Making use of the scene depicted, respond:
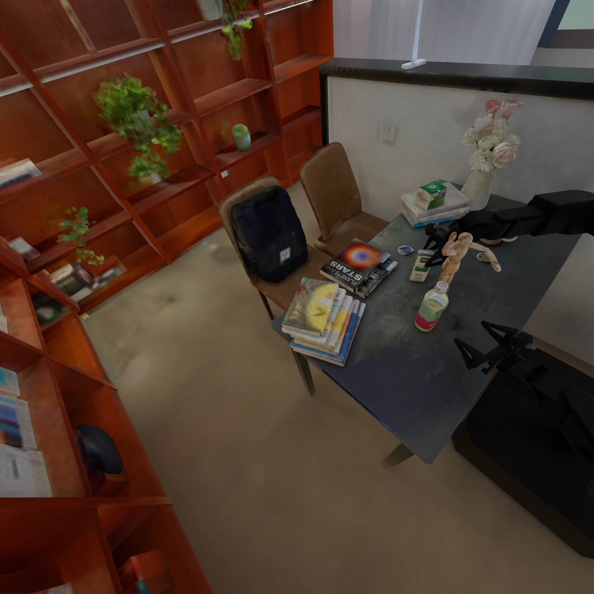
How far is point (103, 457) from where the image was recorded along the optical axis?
1.201 metres

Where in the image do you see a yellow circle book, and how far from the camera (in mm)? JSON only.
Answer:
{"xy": [309, 320], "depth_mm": 803}

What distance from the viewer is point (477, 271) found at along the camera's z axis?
0.962 meters

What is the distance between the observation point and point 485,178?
1063mm

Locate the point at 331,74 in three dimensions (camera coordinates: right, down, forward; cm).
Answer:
(18.7, -121.4, 141.4)

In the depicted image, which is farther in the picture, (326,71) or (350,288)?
(326,71)

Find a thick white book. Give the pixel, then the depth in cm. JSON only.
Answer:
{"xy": [457, 210], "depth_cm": 110.9}

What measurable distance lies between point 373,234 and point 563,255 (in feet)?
2.818

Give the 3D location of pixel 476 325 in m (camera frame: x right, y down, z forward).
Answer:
(0.580, 0.091, 0.836)

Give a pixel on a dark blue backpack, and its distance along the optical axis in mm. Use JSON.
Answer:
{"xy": [282, 235], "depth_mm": 1360}

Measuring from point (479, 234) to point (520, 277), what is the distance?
1.087ft

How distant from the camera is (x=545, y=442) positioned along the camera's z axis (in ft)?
3.404

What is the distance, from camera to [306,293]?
0.869 metres

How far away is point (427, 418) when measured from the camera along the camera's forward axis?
2.286 ft

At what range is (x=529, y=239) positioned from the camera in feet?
3.342

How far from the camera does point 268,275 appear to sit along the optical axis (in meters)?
1.418

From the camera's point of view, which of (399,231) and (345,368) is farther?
(399,231)

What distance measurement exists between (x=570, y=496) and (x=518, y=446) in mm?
188

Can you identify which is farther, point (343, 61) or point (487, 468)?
point (343, 61)

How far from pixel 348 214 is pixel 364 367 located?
3.932 ft
